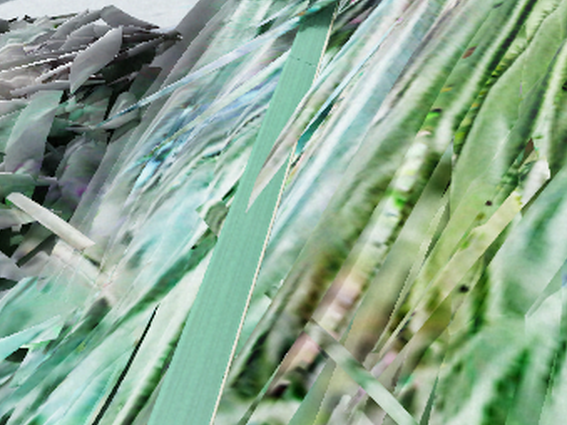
Prompt: Is distance camera to point [146, 342] smaller than 29 centimeters? True or false?
Response: false

Prompt: Between point [452, 328] and point [44, 201], which is further from where the shot was taken?
Response: point [44, 201]

Prompt: Estimate the distance from the camera to point [499, 128].
Response: approx. 42.7 centimeters

Prompt: Does point [422, 138] lie beyond 26 centimeters of the camera? True or false?
Response: true

Prompt: camera to point [393, 67] distance pls
Response: approx. 48.9 centimeters

Prompt: Please estimate how far point [452, 328] lies from point [499, 128].
Response: approx. 12.7 centimeters

